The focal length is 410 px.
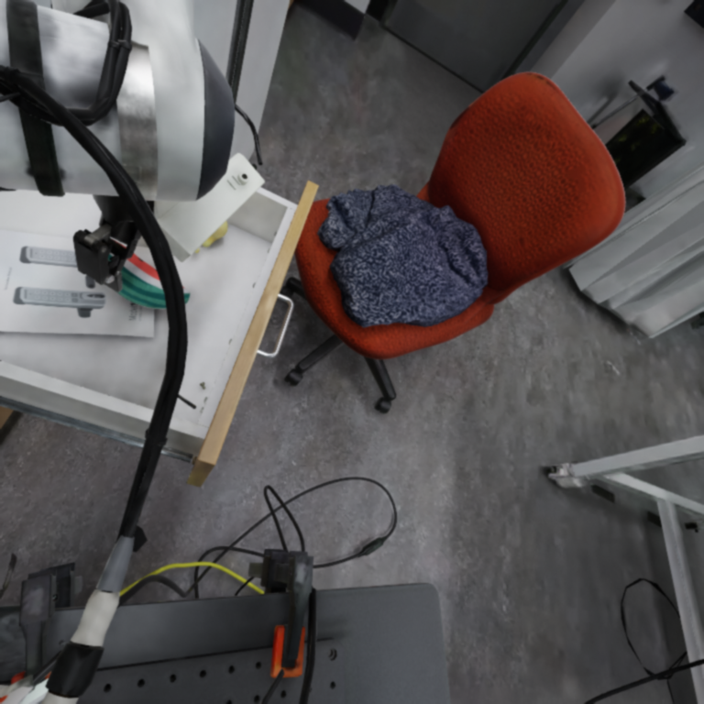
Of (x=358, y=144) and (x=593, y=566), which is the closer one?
(x=593, y=566)

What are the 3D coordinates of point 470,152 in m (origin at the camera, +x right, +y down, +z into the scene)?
(0.321, -0.539, 1.099)

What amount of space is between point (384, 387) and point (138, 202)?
1.307 metres

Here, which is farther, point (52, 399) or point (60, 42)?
point (52, 399)

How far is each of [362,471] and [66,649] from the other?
1.239 m

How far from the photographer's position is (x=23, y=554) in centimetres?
94.4

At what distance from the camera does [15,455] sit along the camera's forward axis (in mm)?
1014

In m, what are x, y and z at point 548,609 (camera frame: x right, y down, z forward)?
(0.702, 0.918, 1.453)

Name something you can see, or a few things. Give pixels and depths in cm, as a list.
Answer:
- dark blue knitted sweater (394, 247): 98.5 cm
- orange office chair (535, 158): 100.5 cm

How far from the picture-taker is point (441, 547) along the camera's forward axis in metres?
1.382

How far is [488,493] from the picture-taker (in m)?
1.555

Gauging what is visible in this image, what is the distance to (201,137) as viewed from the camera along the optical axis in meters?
0.246

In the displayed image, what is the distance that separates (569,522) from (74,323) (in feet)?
6.040

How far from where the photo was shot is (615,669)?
1462mm

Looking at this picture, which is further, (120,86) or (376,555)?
(376,555)

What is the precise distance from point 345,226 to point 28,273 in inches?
29.01

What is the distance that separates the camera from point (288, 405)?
1.369m

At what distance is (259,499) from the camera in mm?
1207
